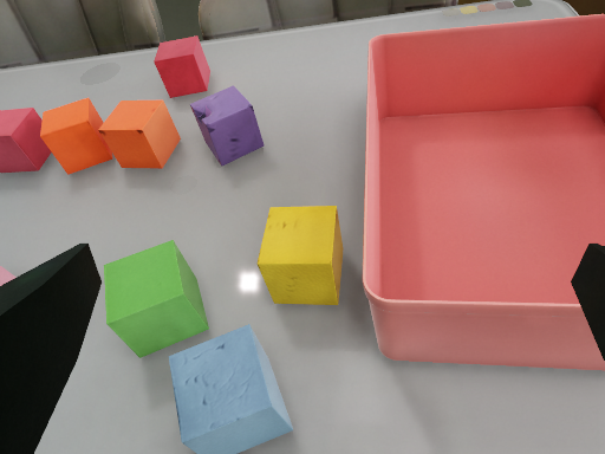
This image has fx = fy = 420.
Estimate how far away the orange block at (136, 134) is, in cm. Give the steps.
Actual size ≈ 9.2 cm
Edge pixels: (101, 134), (179, 134)
Apparent size = 179 − 101 = 78 px
Distance from the camera = focal length × actual size ÷ apparent size = 420 × 9.2 ÷ 78 = 49.5 cm
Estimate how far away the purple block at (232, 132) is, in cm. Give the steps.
Actual size ≈ 7.9 cm
Edge pixels: (215, 93), (242, 155)
Apparent size = √((242 − 215)² + (155 − 93)²) = 68 px
Distance from the camera = focal length × actual size ÷ apparent size = 420 × 7.9 ÷ 68 = 48.8 cm
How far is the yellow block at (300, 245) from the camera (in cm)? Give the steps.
Actual size ≈ 8.3 cm
Edge pixels: (300, 207), (300, 303)
Apparent size = 303 − 207 = 96 px
Distance from the camera = focal length × actual size ÷ apparent size = 420 × 8.3 ÷ 96 = 36.3 cm
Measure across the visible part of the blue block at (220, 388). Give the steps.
Actual size ≈ 8.0 cm
Edge pixels: (202, 342), (245, 450)
Apparent size = √((245 − 202)² + (450 − 342)²) = 116 px
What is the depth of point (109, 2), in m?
0.902
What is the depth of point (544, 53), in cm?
43.5
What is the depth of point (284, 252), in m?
0.328
